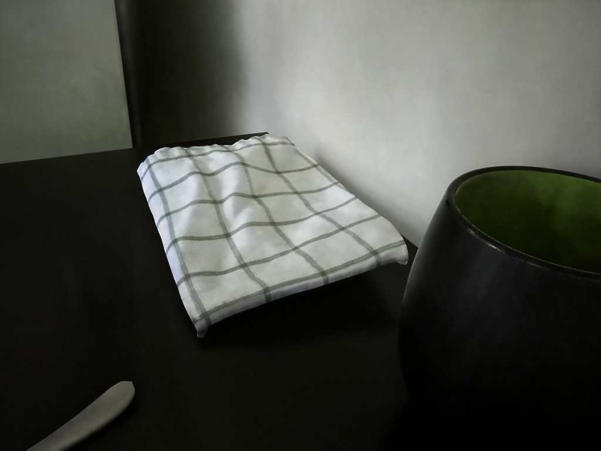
Figure out the depth difference between the surface at <191, 189> and the closer surface at <243, 251>
A: 10.5 centimetres
B: 5.5 centimetres
Answer:
B
in the picture how much farther away the white checked cloth near <238, 206> is than the surface at <300, 416>
A: 55.0 centimetres
B: 27.5 centimetres
C: 13.7 centimetres
Answer:
C
Say which is nearer to the lens: the surface at <563, 215> or the surface at <212, 164>.
A: the surface at <212, 164>
B: the surface at <563, 215>
Answer:
B
As seen in the photo, which lies farther from the camera: the surface at <262, 144> or the surface at <314, 435>?
A: the surface at <314, 435>
B: the surface at <262, 144>
Answer:
B
what's the real distance the white checked cloth near <238, 206> to the surface at <191, 189>
A: 2.5 centimetres
B: 1.5 centimetres
C: 4.2 centimetres
D: 0.9 centimetres
Answer:
C
